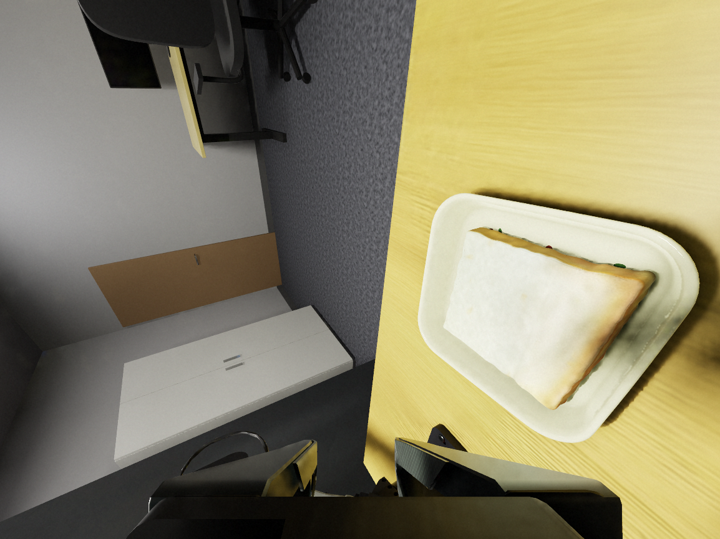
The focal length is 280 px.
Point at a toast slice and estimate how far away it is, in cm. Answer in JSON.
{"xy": [551, 324], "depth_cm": 17.6}
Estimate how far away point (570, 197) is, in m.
0.165
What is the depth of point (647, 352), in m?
0.135
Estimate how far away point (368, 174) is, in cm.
156.3
